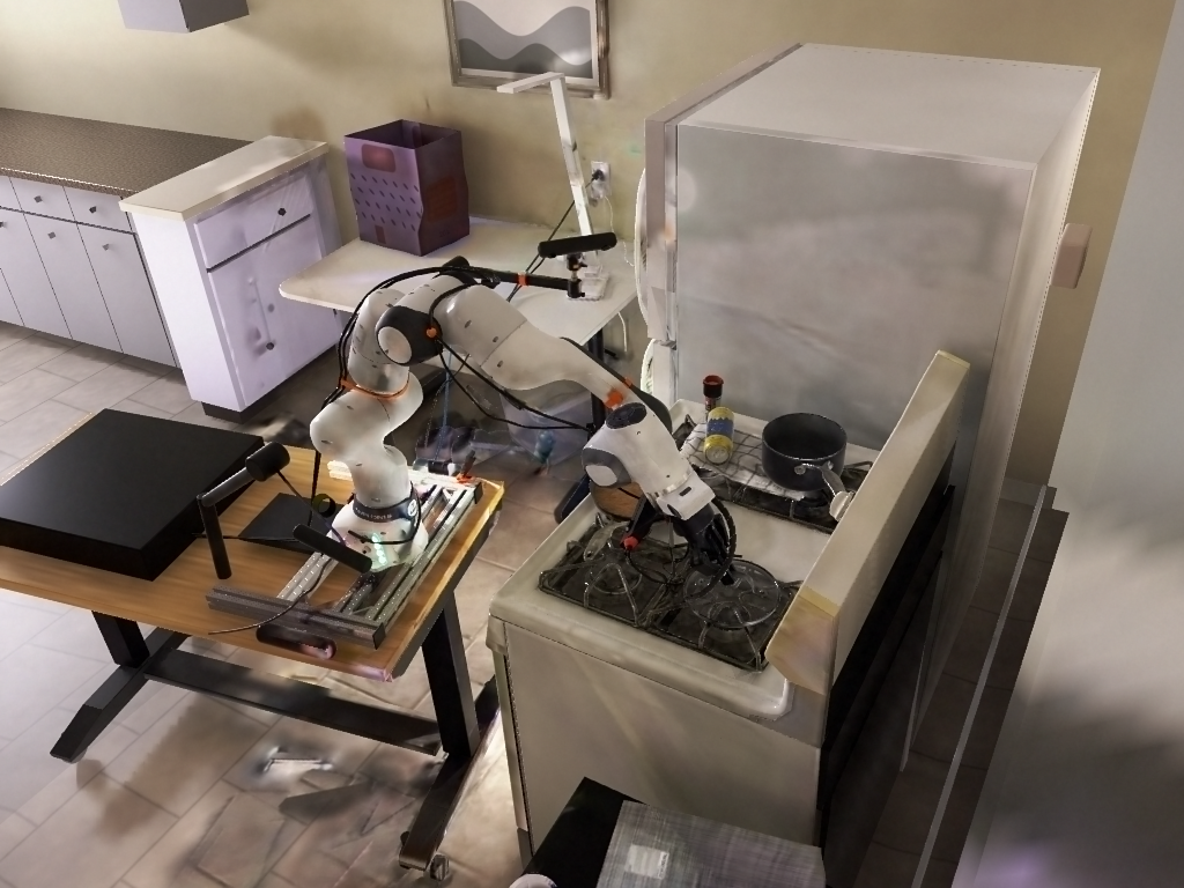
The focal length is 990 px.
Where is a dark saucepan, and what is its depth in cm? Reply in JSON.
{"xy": [785, 446], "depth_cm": 204.3}
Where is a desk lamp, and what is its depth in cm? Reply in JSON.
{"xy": [575, 176], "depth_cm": 289.7}
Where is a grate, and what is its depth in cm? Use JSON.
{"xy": [598, 522], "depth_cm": 193.3}
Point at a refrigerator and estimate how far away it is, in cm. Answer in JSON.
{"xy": [661, 313], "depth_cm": 223.0}
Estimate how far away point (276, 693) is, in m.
2.646
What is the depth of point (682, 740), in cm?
167.7
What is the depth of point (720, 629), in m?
1.709
